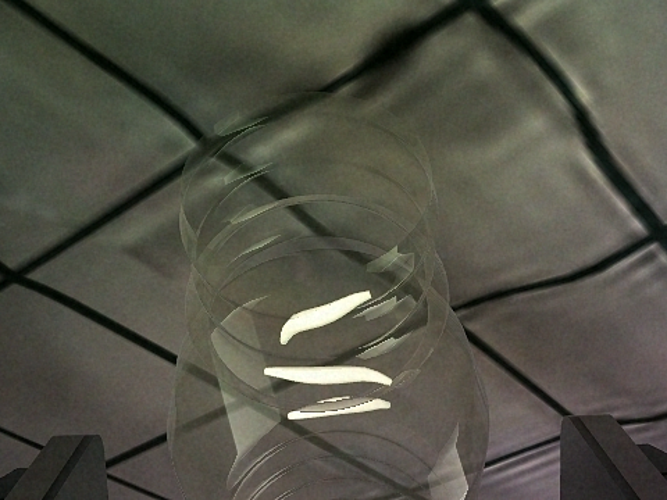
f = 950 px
> How far away from the viewer does point (652, 479) sit in m? Return JSON.
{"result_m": 0.122}
> How far away from the viewer does the clear bottle at pixel (270, 399) sit in m? Return JSON.
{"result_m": 0.092}
> How far away from the viewer does point (71, 495) sit in m? Return JSON.
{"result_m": 0.130}
> How far away from the viewer does point (616, 445) sit in m? Return JSON.
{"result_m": 0.133}
> How far away from the viewer does point (605, 415) sit in m? Return JSON.
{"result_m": 0.144}
